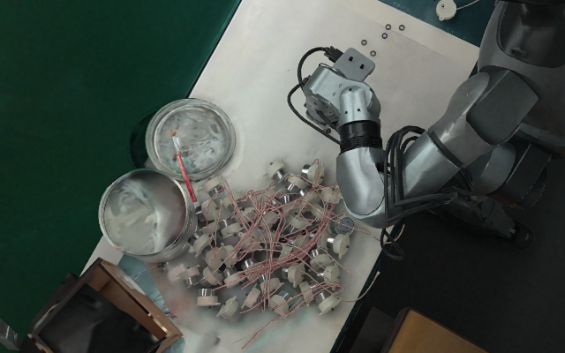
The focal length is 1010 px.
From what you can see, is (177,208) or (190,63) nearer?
(177,208)

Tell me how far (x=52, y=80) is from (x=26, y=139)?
0.104 m

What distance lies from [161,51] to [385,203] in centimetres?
53.8

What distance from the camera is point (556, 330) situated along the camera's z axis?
2.231 meters

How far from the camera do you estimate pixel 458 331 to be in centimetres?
224.3

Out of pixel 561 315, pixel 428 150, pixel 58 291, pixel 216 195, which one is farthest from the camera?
pixel 561 315

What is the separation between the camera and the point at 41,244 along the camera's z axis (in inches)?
62.69

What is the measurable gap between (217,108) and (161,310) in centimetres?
32.5

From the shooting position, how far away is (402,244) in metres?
2.285

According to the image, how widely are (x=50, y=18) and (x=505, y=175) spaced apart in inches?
30.54

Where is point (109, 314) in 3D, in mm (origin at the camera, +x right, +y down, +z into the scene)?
(-250, 199, 1462)

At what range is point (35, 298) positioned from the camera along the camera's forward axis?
157.8cm

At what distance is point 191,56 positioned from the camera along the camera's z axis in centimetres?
163.3

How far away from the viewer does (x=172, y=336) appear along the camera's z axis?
4.850 feet

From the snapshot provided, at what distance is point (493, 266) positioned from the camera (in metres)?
2.264

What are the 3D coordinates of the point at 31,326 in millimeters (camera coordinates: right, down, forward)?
(-362, 216, 1462)

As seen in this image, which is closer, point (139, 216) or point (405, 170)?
point (405, 170)
